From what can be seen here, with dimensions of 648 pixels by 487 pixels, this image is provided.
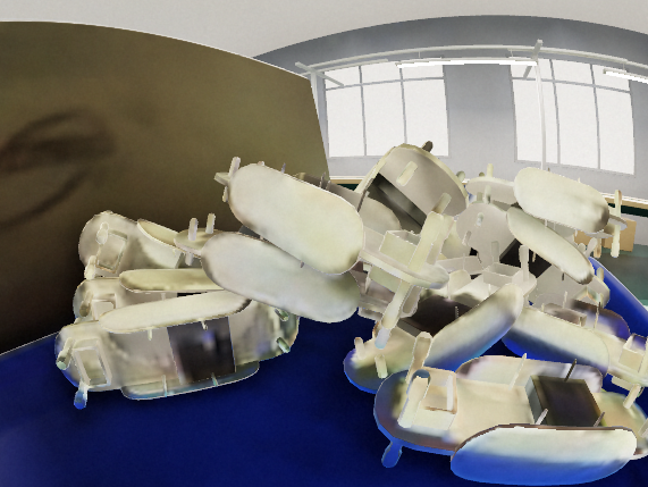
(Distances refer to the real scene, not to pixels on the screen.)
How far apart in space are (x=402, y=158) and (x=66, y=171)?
138mm

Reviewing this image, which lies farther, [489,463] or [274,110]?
[274,110]

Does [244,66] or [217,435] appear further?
[244,66]

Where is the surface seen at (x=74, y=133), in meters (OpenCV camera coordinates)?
(-0.113, -0.053, 0.103)

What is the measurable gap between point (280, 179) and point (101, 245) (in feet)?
0.249

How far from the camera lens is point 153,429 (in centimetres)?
7.3

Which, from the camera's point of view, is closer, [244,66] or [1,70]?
[1,70]

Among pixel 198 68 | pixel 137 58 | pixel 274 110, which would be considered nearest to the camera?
pixel 137 58

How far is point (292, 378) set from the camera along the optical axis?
0.342 feet

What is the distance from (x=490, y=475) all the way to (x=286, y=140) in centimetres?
25.1

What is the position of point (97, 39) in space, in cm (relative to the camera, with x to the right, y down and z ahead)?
(-11.4, -10.9, 10.5)

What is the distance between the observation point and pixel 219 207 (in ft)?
0.606

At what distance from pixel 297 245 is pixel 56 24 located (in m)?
0.164

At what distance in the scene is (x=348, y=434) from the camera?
0.078 m

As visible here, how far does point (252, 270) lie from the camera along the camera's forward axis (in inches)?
3.77

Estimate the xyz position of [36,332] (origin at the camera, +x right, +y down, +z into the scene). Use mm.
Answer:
(-121, 38, 87)

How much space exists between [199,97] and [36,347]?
0.166 meters

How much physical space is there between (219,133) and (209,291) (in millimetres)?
120

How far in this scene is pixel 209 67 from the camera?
0.174 meters

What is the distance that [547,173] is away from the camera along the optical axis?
0.108 metres

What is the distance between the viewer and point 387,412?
0.065 meters

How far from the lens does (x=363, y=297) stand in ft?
0.316

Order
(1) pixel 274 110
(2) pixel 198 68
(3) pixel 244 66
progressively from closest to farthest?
(2) pixel 198 68 → (3) pixel 244 66 → (1) pixel 274 110
